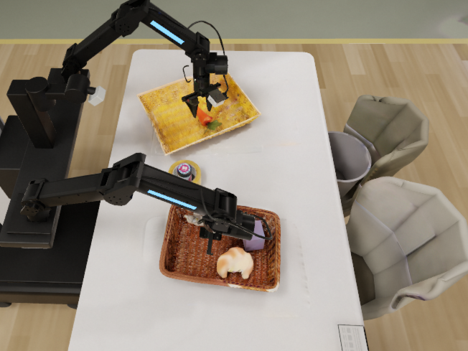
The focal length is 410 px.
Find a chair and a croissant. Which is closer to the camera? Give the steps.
Chair: at (409, 262), depth ≈ 132.5 cm
Croissant: at (226, 263), depth ≈ 119.8 cm
Comparison: 119.8 < 132.5
Closer to the camera: croissant
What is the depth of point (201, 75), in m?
1.363
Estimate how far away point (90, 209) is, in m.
1.915
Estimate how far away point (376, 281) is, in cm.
146.0
